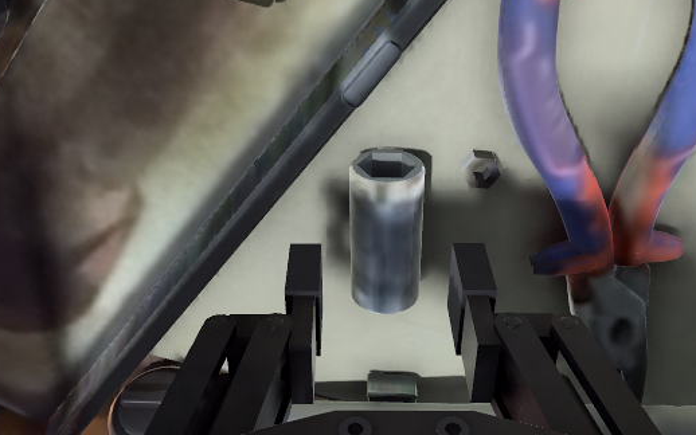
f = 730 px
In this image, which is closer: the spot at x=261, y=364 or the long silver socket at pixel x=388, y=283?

Closer: the spot at x=261, y=364

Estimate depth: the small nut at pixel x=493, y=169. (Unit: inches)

It's about 8.2 in away.

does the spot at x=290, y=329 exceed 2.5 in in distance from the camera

yes

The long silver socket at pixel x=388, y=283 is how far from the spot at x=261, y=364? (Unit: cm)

My estimate is 8.6 cm.

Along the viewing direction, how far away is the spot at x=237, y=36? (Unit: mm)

Depth: 174 mm.

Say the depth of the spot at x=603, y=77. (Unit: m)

About 0.200 m.

